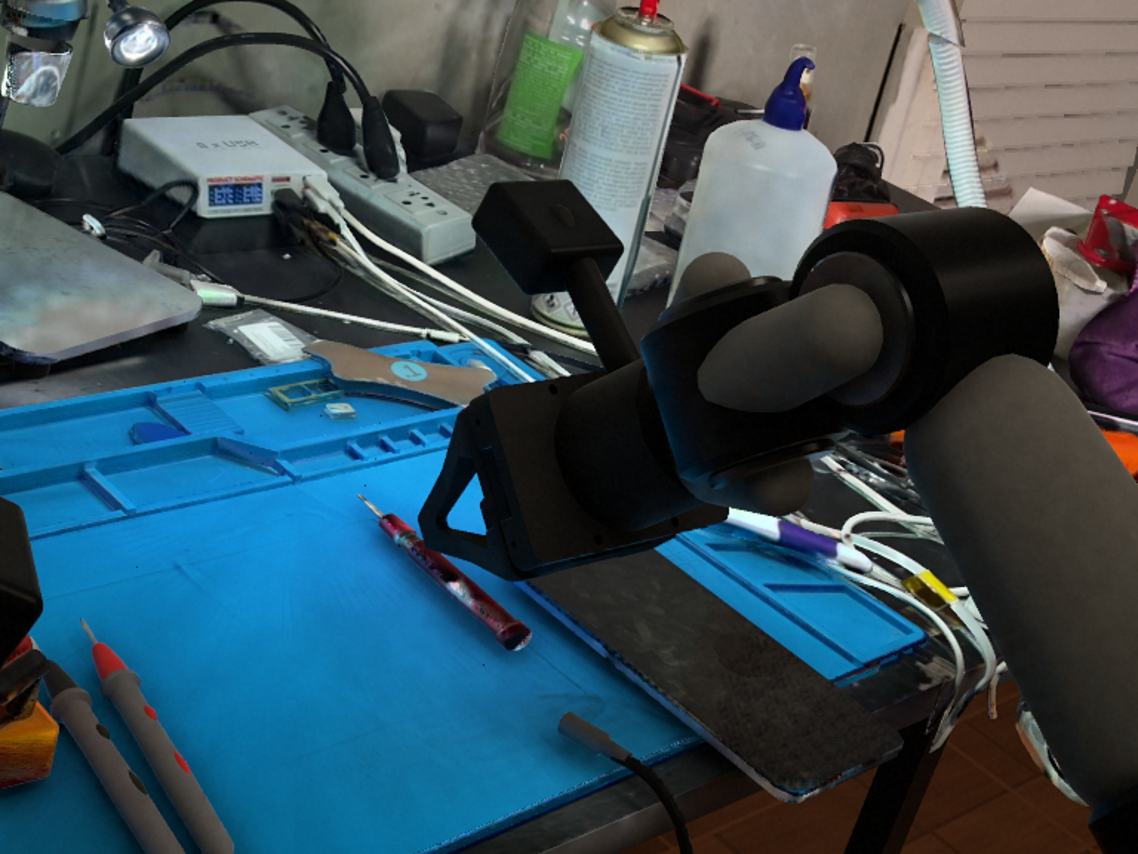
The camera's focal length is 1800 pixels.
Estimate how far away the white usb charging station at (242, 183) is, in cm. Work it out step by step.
True size ≈ 11.6 cm
Opposite edges: (123, 187), (327, 181)
Apparent size = √((327 - 123)² + (187 - 181)²) = 204 px
Distance = focal length × true size / apparent size = 1800 × 11.6 / 204 = 102.4 cm
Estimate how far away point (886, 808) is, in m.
1.38
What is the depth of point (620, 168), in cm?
95.5
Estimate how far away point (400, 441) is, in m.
0.83
